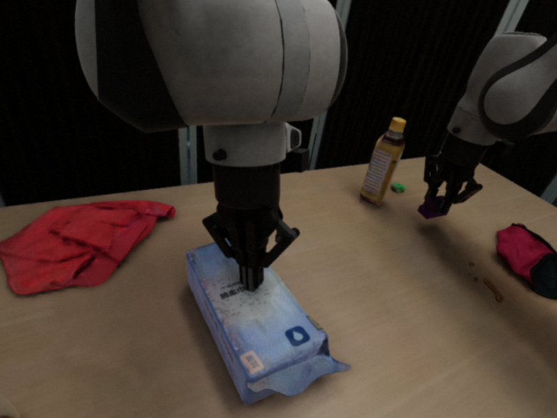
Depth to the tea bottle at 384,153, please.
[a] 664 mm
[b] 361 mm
[a]
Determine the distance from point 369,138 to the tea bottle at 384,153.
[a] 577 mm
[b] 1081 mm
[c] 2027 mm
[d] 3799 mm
[a]
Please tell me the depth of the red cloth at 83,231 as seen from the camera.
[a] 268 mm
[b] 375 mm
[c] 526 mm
[c]
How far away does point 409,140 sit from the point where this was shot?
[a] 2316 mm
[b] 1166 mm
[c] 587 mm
[b]
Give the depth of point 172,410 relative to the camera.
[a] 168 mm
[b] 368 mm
[b]
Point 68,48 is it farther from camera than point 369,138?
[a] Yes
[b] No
[b]
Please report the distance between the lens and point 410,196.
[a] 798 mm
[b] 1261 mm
[a]
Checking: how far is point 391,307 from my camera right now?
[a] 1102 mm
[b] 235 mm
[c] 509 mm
[c]
